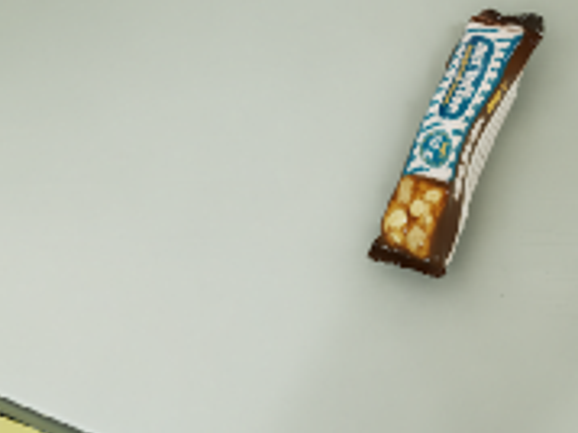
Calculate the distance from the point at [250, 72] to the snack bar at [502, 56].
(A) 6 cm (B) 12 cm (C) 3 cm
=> B
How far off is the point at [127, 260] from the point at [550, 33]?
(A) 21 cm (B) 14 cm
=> A
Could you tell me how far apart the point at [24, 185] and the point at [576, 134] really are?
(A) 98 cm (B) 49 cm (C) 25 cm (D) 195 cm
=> C
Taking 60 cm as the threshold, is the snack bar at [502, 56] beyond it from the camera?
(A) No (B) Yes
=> A
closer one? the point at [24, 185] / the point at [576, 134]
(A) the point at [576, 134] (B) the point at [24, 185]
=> A
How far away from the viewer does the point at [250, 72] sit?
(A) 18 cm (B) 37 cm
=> B
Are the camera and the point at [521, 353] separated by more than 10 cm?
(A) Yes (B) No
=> A
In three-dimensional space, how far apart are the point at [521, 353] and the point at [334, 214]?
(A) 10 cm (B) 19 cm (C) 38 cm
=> A
